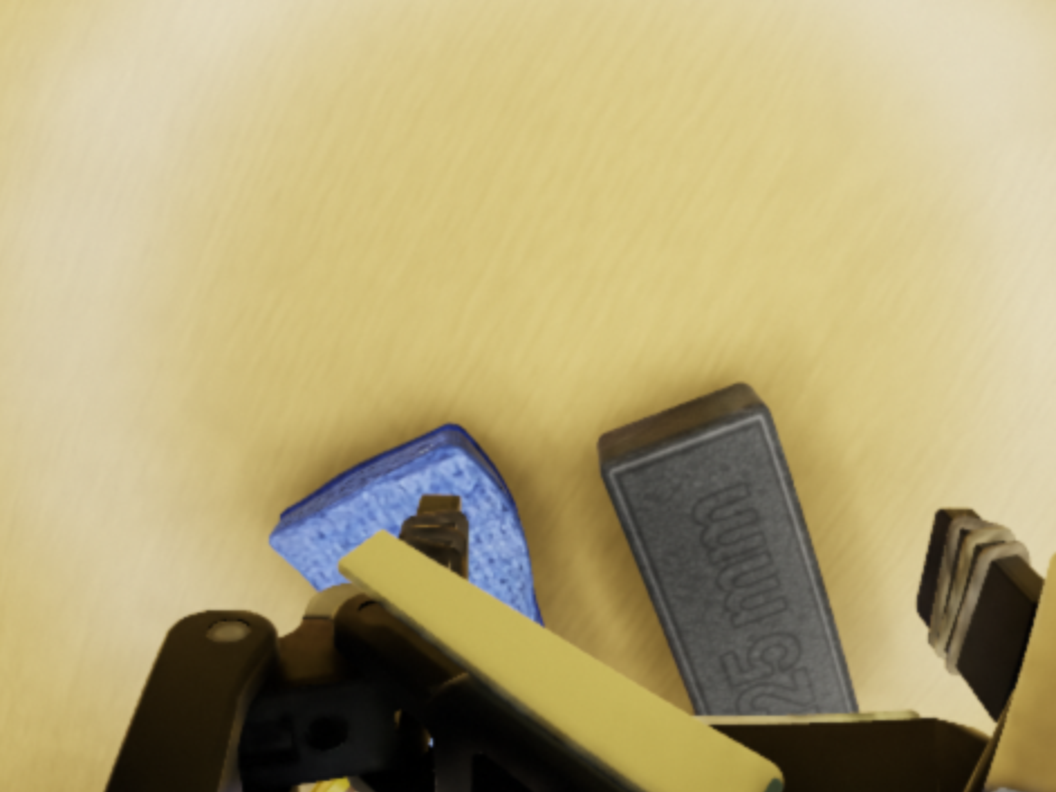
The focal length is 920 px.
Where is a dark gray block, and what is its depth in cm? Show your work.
Pixel: (725, 487)
Endpoints: (650, 597), (811, 543)
Size in the image = √((811 − 650)² + (597 − 543)²) = 170 px
Physical size ≈ 4.9 cm
Depth = focal length × physical size ÷ size in the image = 920 × 4.9 ÷ 170 = 26.5 cm
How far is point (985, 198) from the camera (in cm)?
24.3
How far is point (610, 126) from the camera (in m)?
0.242
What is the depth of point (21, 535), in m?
0.294
